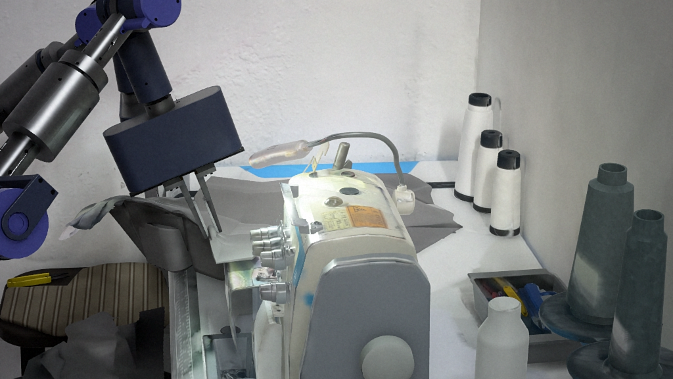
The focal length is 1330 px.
From the camera's viewpoint, the closer of the white thread spool @ (509, 211) and the grey thread cone @ (637, 308) is the grey thread cone.
The depth of the surface at (265, 333) is 1.57 metres.
The camera depth at the surface at (112, 131) is 1.70 metres.
Straight-line distance, the white bottle @ (494, 333) to the grey thread cone @ (637, 308): 0.21 metres.
Looking through the camera, the gooseneck lamp @ (292, 148) is about 1.56 metres away.
